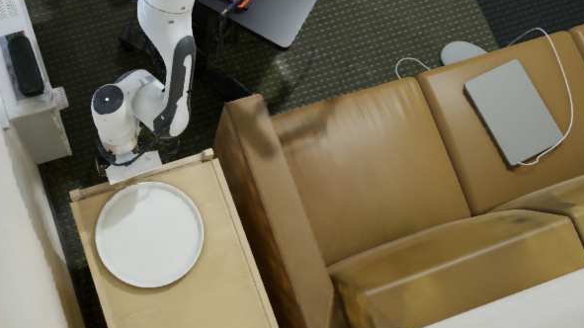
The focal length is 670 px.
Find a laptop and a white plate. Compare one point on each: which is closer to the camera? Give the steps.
Laptop: at (494, 101), depth ≈ 214.7 cm
White plate: at (138, 243), depth ≈ 166.2 cm
Depths: 166.2 < 214.7
Answer: white plate
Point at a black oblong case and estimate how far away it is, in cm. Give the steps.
Location: (30, 74)
Edges: (15, 36), (35, 96)
Size in pixels = √((35 − 15)² + (96 − 36)²) = 63 px
True size ≈ 18.2 cm
Distance = focal length × true size ÷ size in pixels = 670 × 18.2 ÷ 63 = 193.6 cm
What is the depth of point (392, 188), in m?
2.059
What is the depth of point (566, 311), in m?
0.922
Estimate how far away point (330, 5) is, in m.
2.721
